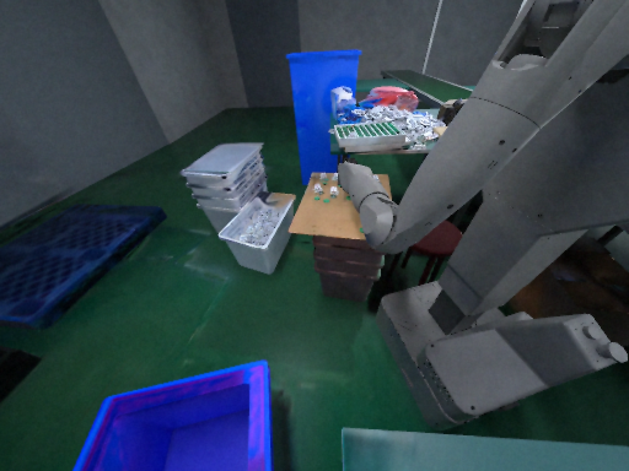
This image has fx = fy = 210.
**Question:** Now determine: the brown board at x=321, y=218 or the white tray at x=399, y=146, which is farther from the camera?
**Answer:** white tray

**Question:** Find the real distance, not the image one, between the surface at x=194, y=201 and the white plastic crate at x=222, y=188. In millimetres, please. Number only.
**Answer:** 1047

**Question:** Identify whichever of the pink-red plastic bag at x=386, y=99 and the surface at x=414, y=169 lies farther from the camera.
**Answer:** surface at x=414, y=169

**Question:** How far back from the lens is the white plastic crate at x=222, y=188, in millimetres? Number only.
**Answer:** 1434

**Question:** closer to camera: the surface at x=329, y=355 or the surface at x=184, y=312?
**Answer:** surface at x=329, y=355

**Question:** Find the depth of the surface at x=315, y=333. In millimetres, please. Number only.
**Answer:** 1177

